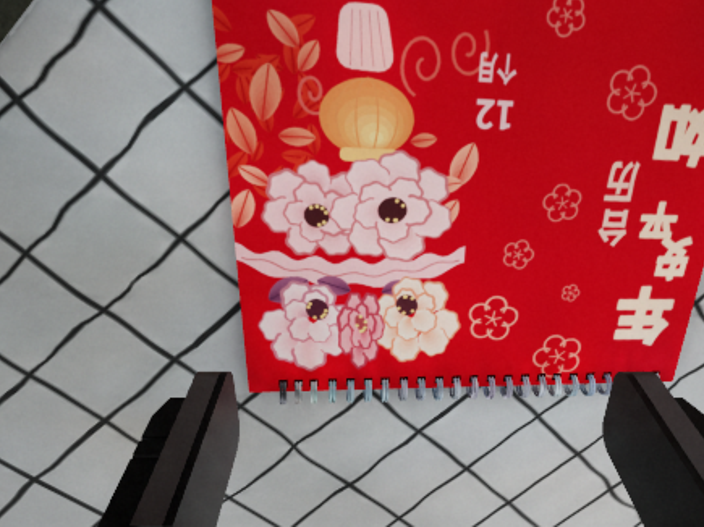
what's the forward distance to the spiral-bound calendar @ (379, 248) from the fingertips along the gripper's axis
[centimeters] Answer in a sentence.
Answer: Moving straight along its axis, the tool tip reaches the level of the spiral-bound calendar @ (379, 248) after 9.5 centimetres.
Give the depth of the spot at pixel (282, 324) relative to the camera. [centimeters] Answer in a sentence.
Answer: The estimated depth of the spot at pixel (282, 324) from the camera is 22.5 centimetres.
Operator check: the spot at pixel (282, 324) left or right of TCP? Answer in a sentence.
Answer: Relative to the gripper, the spot at pixel (282, 324) is on the left.
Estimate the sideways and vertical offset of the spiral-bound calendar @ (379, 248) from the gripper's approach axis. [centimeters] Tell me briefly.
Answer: You'd move 0.8 centimetres left and 1.4 centimetres down.
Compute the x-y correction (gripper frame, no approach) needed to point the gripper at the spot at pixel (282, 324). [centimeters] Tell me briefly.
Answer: The gripper should go 4.9 centimetres left and 4.8 centimetres down.
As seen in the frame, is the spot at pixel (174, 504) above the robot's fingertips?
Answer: No.
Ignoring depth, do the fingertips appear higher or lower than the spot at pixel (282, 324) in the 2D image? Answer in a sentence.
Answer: In the 2D image, the fingertips appear lower than the spot at pixel (282, 324).
